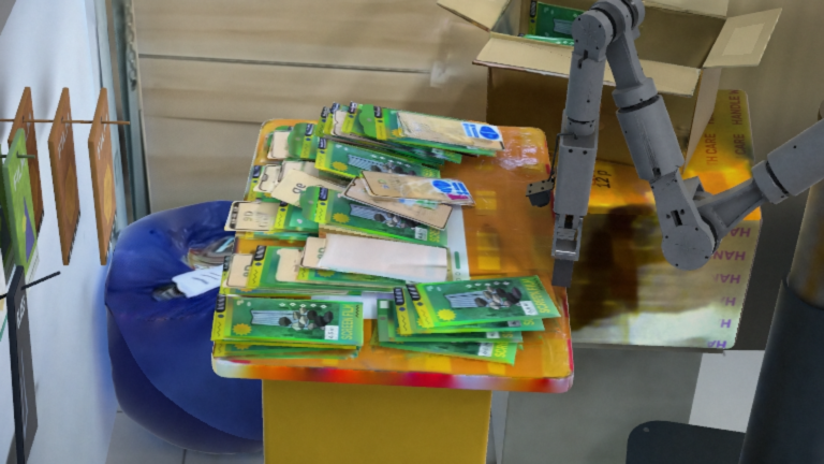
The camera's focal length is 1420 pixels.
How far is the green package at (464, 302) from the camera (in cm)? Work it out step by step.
Actual size ~ 18.6 cm
Edges: (414, 306), (549, 296)
Size in the image = sqrt((549 - 414)**2 + (306 - 296)**2) = 135 px
Distance = focal length * actual size / size in the image = 1420 * 18.6 / 135 = 195.6 cm
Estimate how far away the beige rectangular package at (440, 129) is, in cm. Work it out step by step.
Actual size ~ 16.6 cm
Edges: (398, 123), (503, 139)
Size in the image = sqrt((503 - 398)**2 + (139 - 123)**2) = 106 px
Distance = focal length * actual size / size in the image = 1420 * 16.6 / 106 = 222.4 cm
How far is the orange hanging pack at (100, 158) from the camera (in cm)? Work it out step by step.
Actual size ~ 20.1 cm
Edges: (96, 105), (108, 255)
Size in the image = sqrt((108 - 96)**2 + (255 - 105)**2) = 150 px
Distance = focal length * actual size / size in the image = 1420 * 20.1 / 150 = 190.3 cm
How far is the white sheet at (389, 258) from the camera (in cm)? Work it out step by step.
Actual size ~ 17.1 cm
Edges: (324, 249), (447, 267)
Size in the image = sqrt((447 - 324)**2 + (267 - 249)**2) = 124 px
Distance = focal length * actual size / size in the image = 1420 * 17.1 / 124 = 195.8 cm
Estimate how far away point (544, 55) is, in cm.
237.4
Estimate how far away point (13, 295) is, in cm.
138.3
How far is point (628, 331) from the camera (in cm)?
253.0
